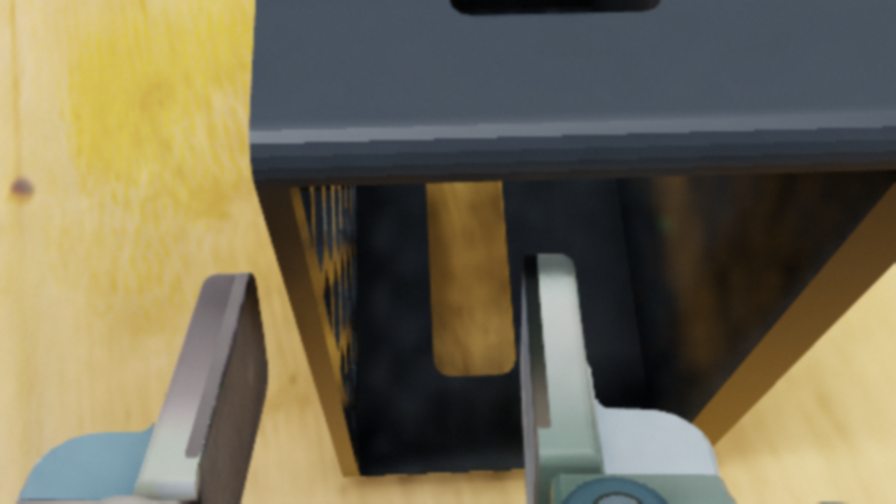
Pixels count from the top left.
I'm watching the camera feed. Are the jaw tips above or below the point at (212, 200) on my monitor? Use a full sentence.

In the picture, the jaw tips are below the point at (212, 200).

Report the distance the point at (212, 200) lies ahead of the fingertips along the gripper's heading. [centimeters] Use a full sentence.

For the fingertips to be even with the point at (212, 200), the arm must advance 10.2 centimeters.

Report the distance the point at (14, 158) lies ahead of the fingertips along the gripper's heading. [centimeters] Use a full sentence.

For the fingertips to be even with the point at (14, 158), the arm must advance 11.2 centimeters.

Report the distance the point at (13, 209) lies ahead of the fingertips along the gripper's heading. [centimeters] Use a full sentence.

For the fingertips to be even with the point at (13, 209), the arm must advance 9.9 centimeters.

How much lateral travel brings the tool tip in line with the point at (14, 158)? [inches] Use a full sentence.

The side-to-side move that centers the gripper on the point at (14, 158) is 4.1 inches to the left.

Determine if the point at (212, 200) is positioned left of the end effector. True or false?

True

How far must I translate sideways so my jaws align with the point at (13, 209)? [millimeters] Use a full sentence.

The off-center distance of the point at (13, 209) from the gripper centerline is 101 millimeters to the left.

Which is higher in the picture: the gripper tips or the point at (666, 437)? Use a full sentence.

The gripper tips are higher in the picture.

